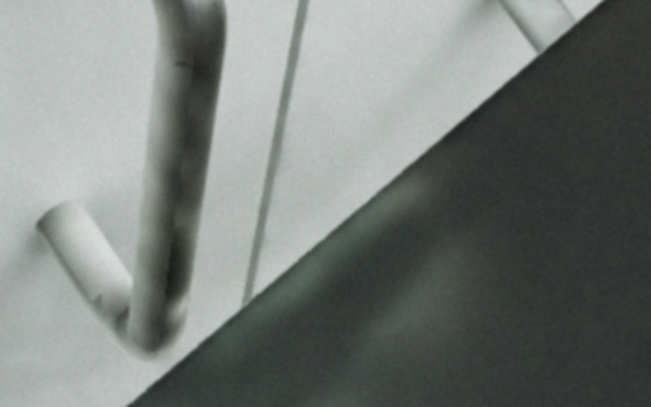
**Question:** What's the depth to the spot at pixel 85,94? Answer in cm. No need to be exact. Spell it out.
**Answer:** thirty-six centimetres

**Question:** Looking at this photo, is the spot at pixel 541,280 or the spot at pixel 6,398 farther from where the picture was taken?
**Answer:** the spot at pixel 6,398

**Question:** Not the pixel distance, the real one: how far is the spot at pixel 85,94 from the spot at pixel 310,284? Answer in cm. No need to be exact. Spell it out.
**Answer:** sixteen centimetres

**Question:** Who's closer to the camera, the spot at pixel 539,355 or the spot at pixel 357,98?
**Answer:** the spot at pixel 539,355

